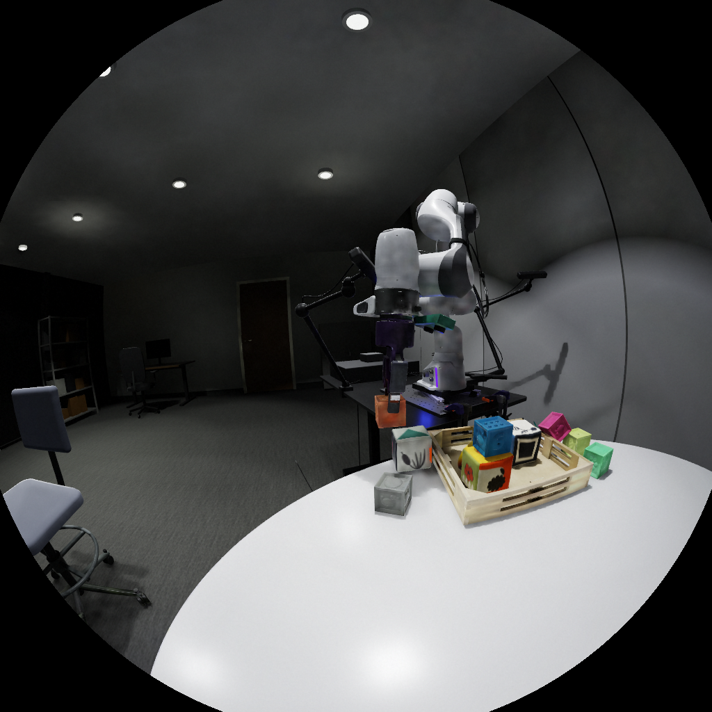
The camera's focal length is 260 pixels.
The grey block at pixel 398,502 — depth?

Looks like 39.0 centimeters.

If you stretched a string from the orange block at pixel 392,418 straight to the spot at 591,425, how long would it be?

Looks like 130.6 centimeters.

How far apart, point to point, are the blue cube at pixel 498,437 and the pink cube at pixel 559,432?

Looks like 24.9 centimeters.

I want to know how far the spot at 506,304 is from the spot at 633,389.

Looks like 107.6 centimeters.

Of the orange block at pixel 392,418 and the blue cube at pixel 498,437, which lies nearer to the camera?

The blue cube is closer.

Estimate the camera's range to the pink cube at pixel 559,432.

Approximately 46.4 centimeters.

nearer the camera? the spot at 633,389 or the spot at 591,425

The spot at 633,389 is nearer.

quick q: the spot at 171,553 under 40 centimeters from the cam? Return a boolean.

False

